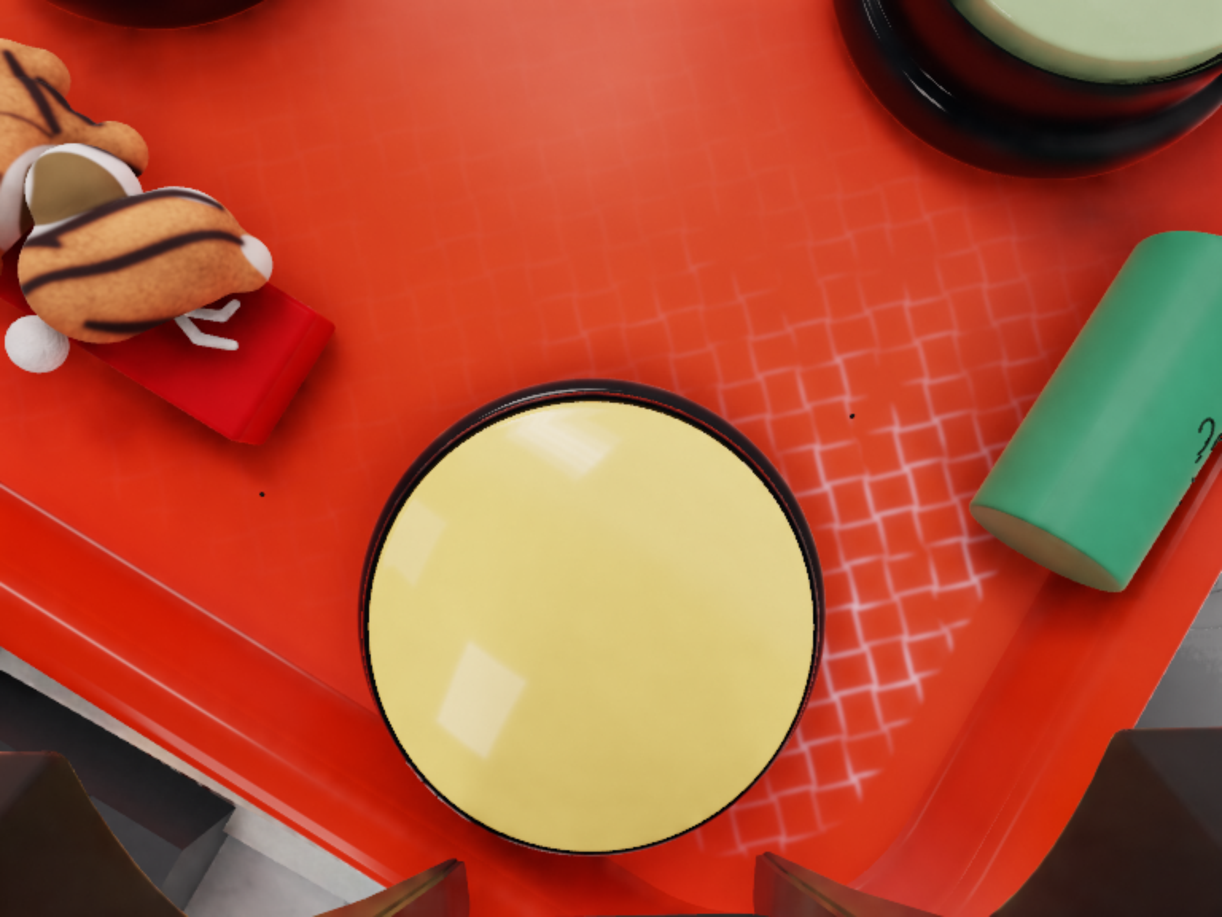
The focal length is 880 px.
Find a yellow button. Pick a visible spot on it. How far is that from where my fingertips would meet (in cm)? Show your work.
Where the fingertips would meet: at (611, 878), depth: about 14.8 cm
Yellow button: at (587, 678), depth: about 13.2 cm
Forward = object depth - fingertip depth = 13.2 - 14.8 = -1.6 cm
Right of the fingertips: about -0.3 cm
Down from the fingertips: about -3.8 cm
Straight-line distance = sqrt(forward^2 + right^2 + down^2) = sqrt((-1.6)^2 + (-0.3)^2 + (-3.8)^2) = 4.1 cm
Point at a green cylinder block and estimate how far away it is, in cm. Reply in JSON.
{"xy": [1076, 495], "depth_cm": 14.6}
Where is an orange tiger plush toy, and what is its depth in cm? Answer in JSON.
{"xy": [89, 223], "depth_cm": 14.4}
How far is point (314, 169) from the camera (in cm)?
17.8
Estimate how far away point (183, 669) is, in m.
0.163
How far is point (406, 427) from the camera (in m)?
0.175
